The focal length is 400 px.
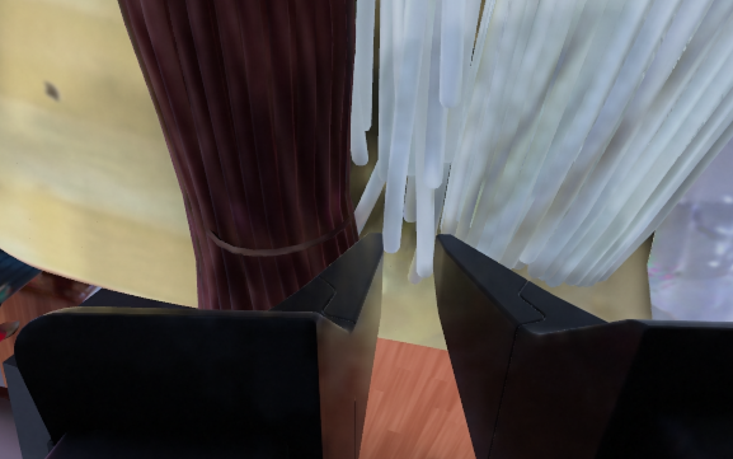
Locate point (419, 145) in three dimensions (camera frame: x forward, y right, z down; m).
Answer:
(0.126, 0.017, -0.026)

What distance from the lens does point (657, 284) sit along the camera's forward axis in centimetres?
15.4

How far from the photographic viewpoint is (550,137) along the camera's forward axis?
0.334ft

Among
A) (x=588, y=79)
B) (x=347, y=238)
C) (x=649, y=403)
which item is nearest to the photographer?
(x=649, y=403)

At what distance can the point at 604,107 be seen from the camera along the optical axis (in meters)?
0.094

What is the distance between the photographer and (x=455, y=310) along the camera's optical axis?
0.287 ft

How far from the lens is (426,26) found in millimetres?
112

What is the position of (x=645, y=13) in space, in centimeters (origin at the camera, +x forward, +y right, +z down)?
(8.4, 5.9, -4.6)

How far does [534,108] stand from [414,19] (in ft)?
0.129

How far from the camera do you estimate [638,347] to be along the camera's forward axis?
3.6 cm

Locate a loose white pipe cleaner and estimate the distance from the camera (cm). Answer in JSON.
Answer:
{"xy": [403, 134], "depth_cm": 11.8}

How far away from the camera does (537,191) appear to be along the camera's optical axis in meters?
0.111

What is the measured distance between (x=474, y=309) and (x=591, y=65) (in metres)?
0.063

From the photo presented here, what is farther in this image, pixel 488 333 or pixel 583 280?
pixel 583 280

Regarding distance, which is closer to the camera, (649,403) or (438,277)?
(649,403)

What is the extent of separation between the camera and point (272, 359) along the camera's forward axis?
37 mm

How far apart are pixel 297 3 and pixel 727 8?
89 mm

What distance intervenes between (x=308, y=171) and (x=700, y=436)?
96 millimetres
